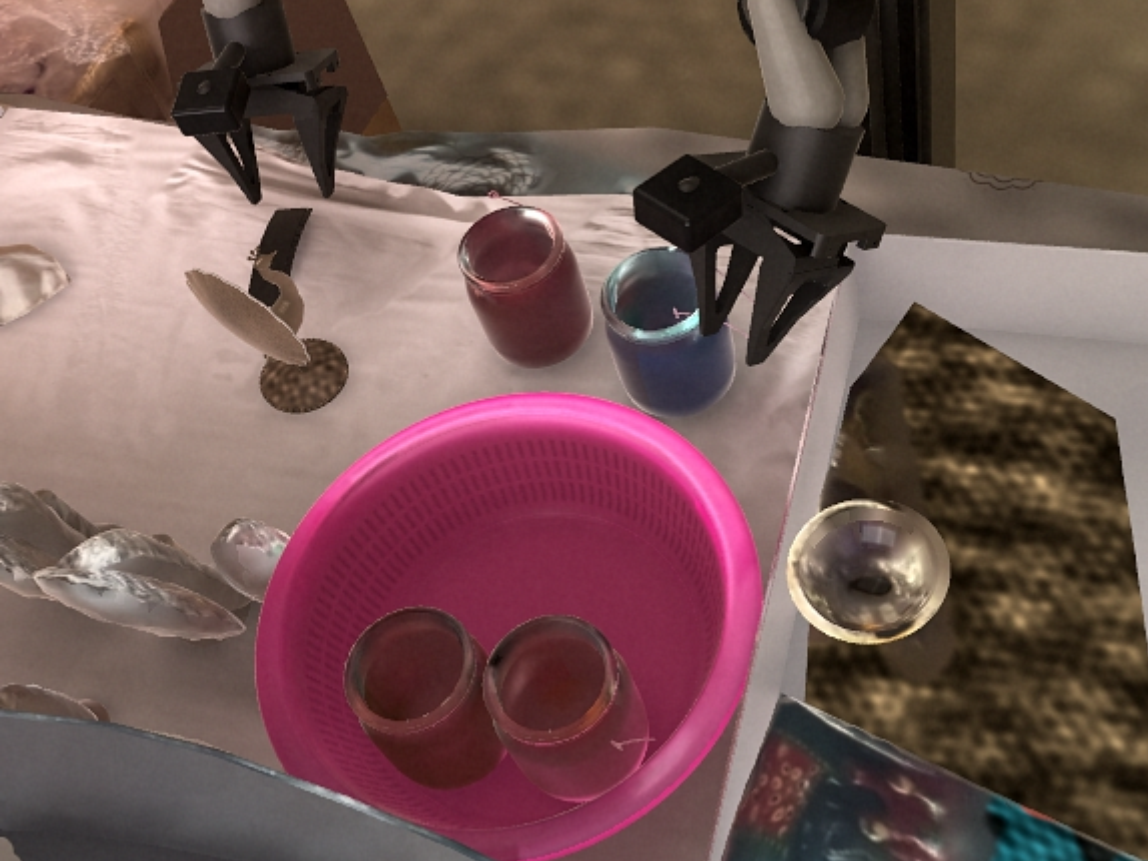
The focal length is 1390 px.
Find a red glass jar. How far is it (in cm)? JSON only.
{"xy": [433, 723], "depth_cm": 78.0}
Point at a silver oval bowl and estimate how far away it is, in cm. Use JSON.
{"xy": [864, 545], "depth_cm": 78.4}
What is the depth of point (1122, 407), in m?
0.916
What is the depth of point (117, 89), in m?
1.409
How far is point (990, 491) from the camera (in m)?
0.818
